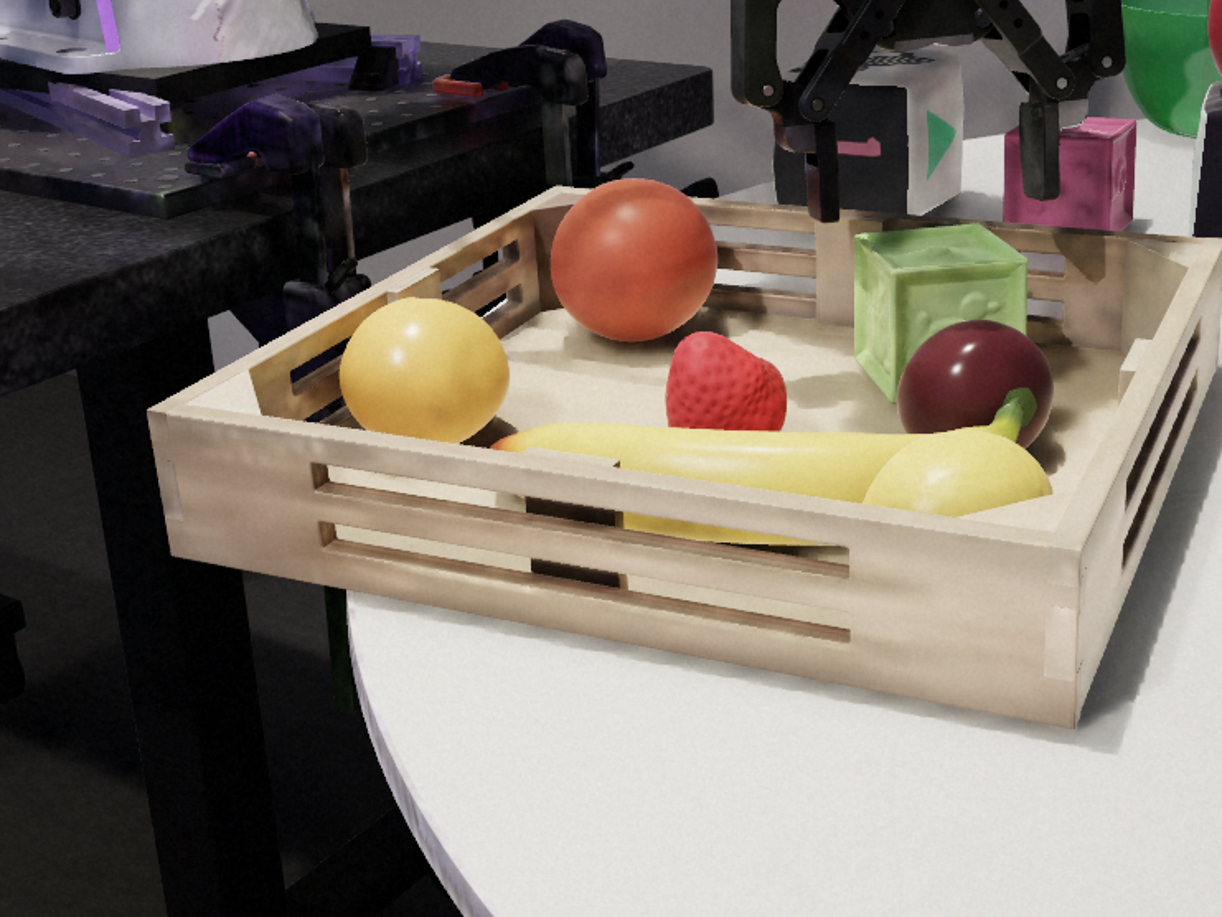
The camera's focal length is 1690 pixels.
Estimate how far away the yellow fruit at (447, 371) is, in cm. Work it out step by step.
Physical span ≈ 6.0 cm
Edges: (343, 356), (509, 380)
Apparent span = √((509 - 343)² + (380 - 356)²) = 168 px
Distance = focal length × physical span / apparent span = 1690 × 6.0 / 168 = 60.4 cm
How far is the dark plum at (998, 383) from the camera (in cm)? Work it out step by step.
Physical span ≈ 5.2 cm
Edges: (903, 371), (1053, 390)
Apparent span = √((1053 - 903)² + (390 - 371)²) = 151 px
Distance = focal length × physical span / apparent span = 1690 × 5.2 / 151 = 58.2 cm
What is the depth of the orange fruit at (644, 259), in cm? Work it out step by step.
Physical span ≈ 6.9 cm
Edges: (550, 259), (717, 259)
Apparent span = 717 - 550 = 167 px
Distance = focal length × physical span / apparent span = 1690 × 6.9 / 167 = 69.8 cm
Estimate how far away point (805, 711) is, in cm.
46.3
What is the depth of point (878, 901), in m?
0.388
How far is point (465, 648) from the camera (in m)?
0.501
